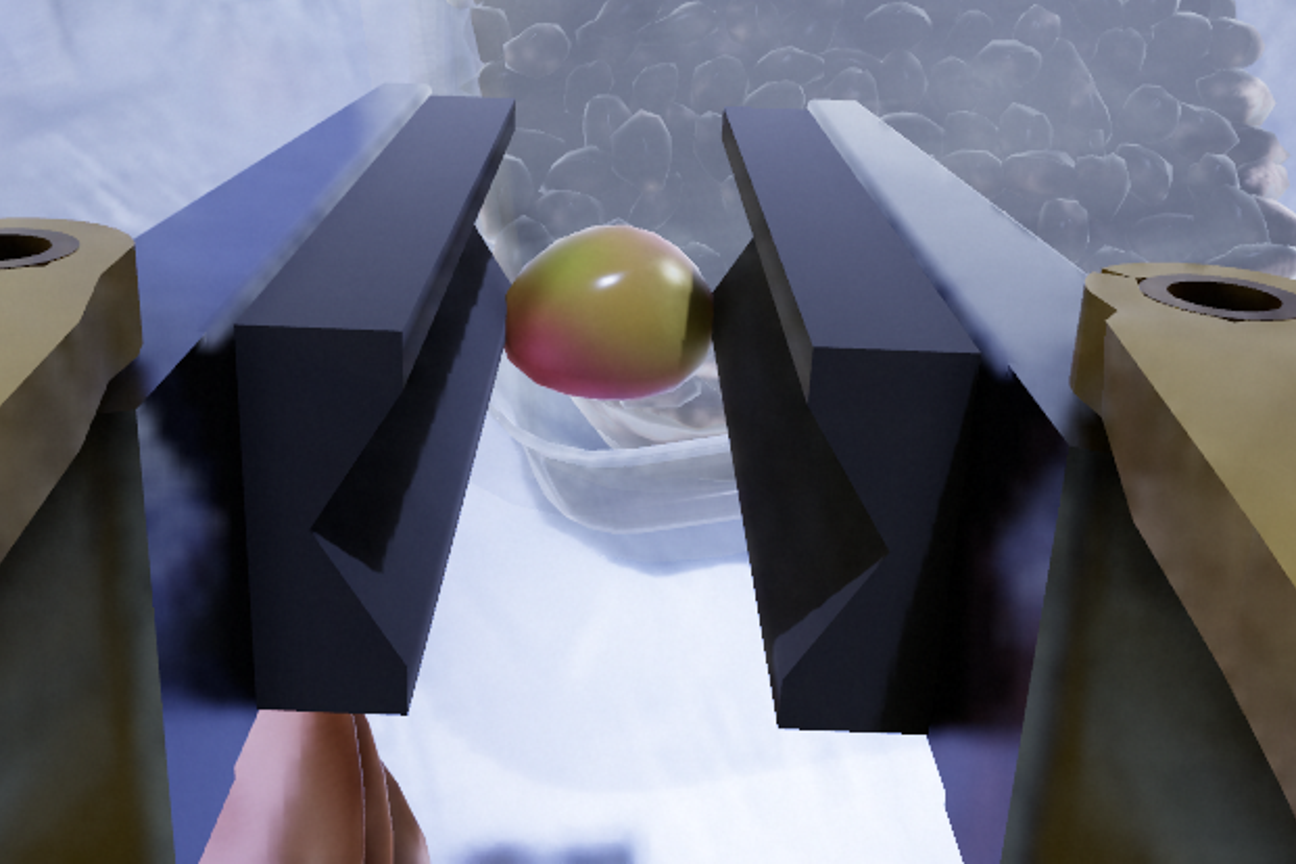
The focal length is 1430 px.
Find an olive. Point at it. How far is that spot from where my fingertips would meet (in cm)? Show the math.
Where the fingertips would meet: at (614, 217), depth ≈ 12.8 cm
Olive: at (568, 303), depth ≈ 12.2 cm
Forward = object depth − fingertip depth = 12.2 − 12.8 = -0.6 cm
Right of the fingertips ≈ -0.4 cm
Down from the fingertips ≈ 0.8 cm
Distance = √(forward² + right² + down²) = √((-0.6)² + (-0.4)² + 0.8²) = 1.1 cm
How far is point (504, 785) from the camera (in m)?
0.210
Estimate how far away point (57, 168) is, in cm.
26.3
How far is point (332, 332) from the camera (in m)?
0.064
